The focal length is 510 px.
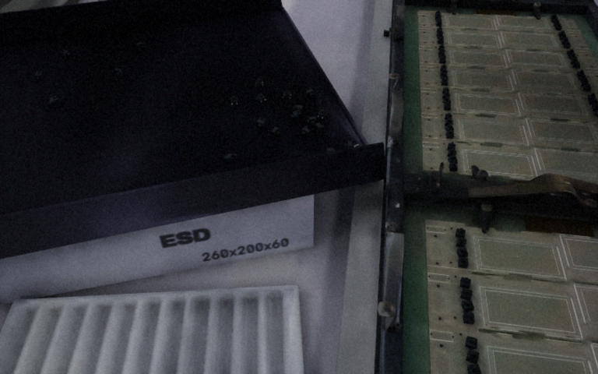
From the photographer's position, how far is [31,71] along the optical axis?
0.53 meters

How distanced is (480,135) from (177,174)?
26.5 cm

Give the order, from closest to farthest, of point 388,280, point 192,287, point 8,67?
point 388,280 → point 192,287 → point 8,67

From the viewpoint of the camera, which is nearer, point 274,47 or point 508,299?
point 508,299

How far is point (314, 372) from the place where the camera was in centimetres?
35.4

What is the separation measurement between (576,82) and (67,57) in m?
0.53

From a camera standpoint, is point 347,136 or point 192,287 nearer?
point 192,287

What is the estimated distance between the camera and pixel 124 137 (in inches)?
17.42

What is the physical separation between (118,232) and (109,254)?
3.5 centimetres

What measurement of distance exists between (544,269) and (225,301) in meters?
0.23

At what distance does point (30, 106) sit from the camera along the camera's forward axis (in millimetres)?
479

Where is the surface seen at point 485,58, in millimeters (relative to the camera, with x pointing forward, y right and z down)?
(554, 203, -140)

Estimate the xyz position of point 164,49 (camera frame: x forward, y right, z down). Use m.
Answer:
(0.557, -0.147, -0.150)

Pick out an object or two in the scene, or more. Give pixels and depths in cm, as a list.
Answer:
- pale rectangular panel [533,123]: 46.7 cm

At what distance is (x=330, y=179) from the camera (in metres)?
0.39

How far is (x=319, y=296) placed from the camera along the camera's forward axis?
0.40m

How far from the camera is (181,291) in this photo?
0.41 m

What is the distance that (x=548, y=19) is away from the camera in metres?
0.62
